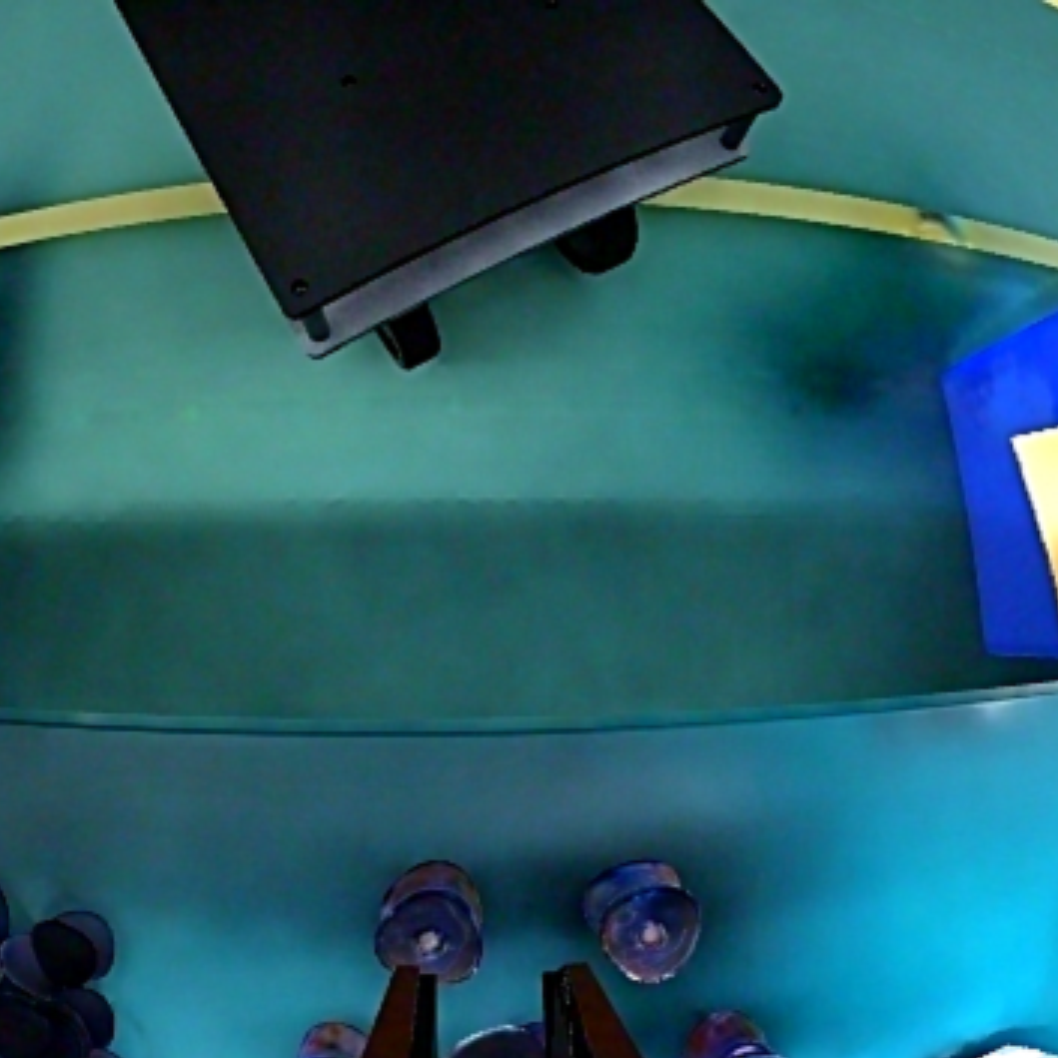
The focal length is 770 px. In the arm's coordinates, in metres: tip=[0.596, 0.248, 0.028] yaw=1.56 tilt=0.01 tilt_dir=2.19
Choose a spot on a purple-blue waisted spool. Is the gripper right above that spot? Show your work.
Purple-blue waisted spool: at (325, 1047)
Spot straight below the gripper: (482, 924)
Error right in the image: about -0.038 m
Error up in the image: about -0.030 m
Image right, in the arm's axes = (cos(yaw), sin(yaw)) = (cos(1.56), sin(1.56)) = (0.011, 1.000)
Image up, in the arm's axes = (-sin(yaw), cos(yaw)) = (-1.000, 0.011)
Move = error right * image right + error up * image up = -0.038 * (0.011, 1.000) + (-0.030) * (-1.000, 0.011) = (0.030, -0.038) m
Target = tip + move = (0.596, 0.248) + (0.030, -0.038) = (0.626, 0.210) m
Distance to move = sqrt(0.030^2 + (-0.038)^2) = 0.048 m
Lined up (within 0.02 m)? 0.048 >= 0.02, so no
